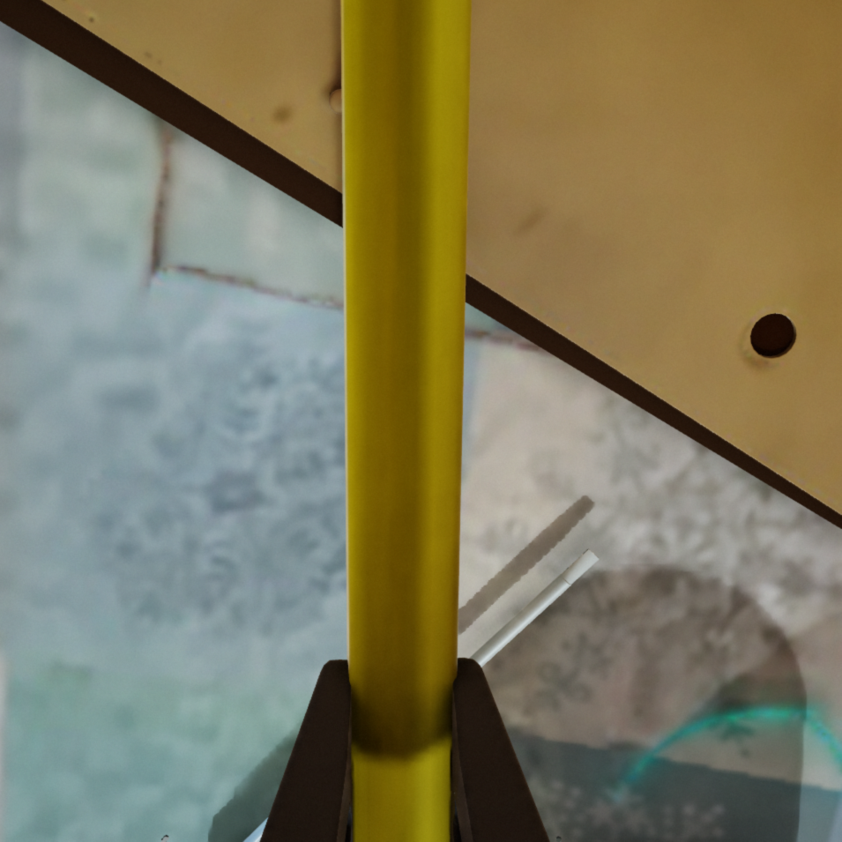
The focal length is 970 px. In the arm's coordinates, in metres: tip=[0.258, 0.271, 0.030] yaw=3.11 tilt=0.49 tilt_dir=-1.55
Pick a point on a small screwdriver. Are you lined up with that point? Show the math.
Small screwdriver: pixel (547, 599)
Spot straight below the gripper: (408, 451)
Error right in the picture ≈ 0.029 m
Error up in the picture ≈ -0.030 m
Picture right, in the arm's axes = (cos(yaw), sin(yaw)) = (cos(3.11), sin(3.11)) = (-1.000, 0.032)
Picture up, in the arm's axes = (-sin(yaw), cos(yaw)) = (-0.032, -1.000)
Move = error right × picture right + error up × picture up = 0.029 × (-1.000, 0.032) + (-0.030) × (-0.032, -1.000) = (-0.028, 0.031) m
Goal = tip + move = (0.258, 0.271) + (-0.028, 0.031) = (0.230, 0.302) m
Distance to move = √((-0.028)² + 0.031²) = 0.042 m
Lined up (within 0.02 m)? 0.042 ≥ 0.02, so no
